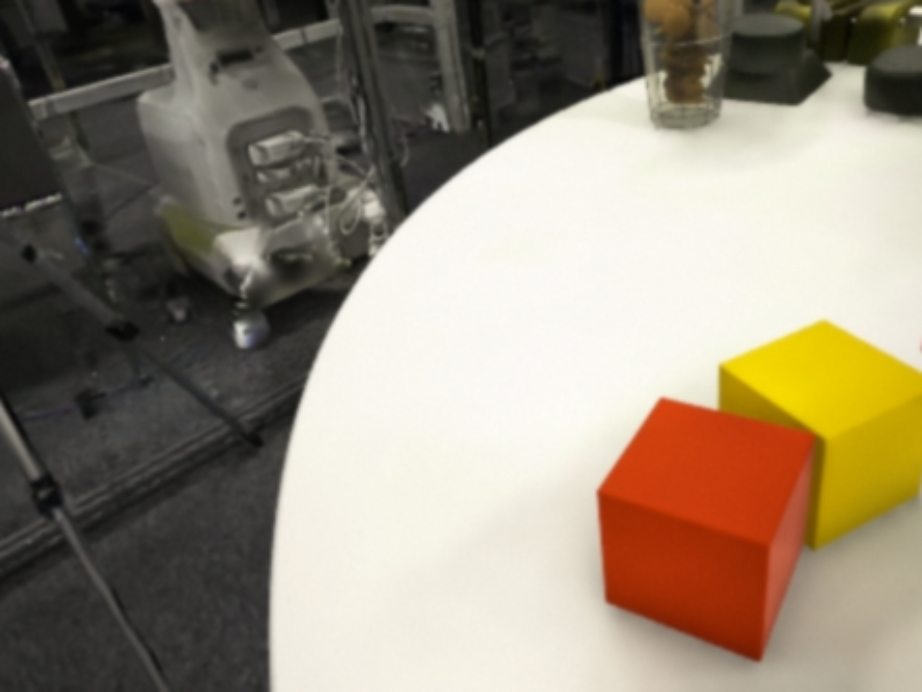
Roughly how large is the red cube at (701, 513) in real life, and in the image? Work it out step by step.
Physical size ≈ 6.8 cm
Edge pixels: (661, 623), (737, 416)
Size in the image = √((737 - 661)² + (623 - 416)²) = 221 px
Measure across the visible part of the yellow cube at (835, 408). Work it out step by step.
Physical size ≈ 6.8 cm
Edge pixels: (793, 331), (890, 509)
Size in the image = √((890 - 793)² + (509 - 331)²) = 203 px
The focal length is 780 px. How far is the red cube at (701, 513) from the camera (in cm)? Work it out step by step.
Distance from the camera = focal length · physical size / size in the image = 780 · 6.8 / 221 = 24.0 cm
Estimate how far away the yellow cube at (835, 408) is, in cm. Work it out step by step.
Distance from the camera = focal length · physical size / size in the image = 780 · 6.8 / 203 = 26.1 cm
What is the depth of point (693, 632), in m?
0.238
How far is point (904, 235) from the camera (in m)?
0.438
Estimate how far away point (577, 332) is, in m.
0.395
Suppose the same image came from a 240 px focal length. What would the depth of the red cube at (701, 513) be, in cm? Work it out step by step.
Distance from the camera = focal length · physical size / size in the image = 240 · 6.8 / 221 = 7.4 cm
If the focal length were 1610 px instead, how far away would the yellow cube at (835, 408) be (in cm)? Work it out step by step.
Distance from the camera = focal length · physical size / size in the image = 1610 · 6.8 / 203 = 53.9 cm
